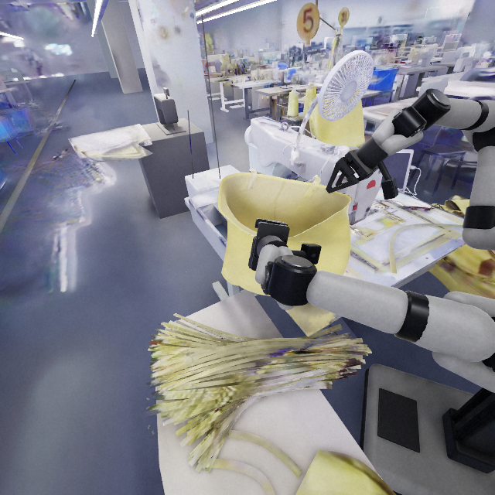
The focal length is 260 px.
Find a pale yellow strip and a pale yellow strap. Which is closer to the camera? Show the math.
Pale yellow strip: at (390, 257), depth ≈ 85.1 cm
Pale yellow strap: at (251, 472), depth ≈ 71.2 cm
Comparison: 71.2 < 85.1
Closer to the camera: pale yellow strap
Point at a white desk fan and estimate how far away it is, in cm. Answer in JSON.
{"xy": [351, 83], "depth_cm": 80.3}
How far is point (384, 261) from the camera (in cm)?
84.8
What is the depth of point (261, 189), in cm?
76.6
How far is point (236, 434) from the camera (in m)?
0.783
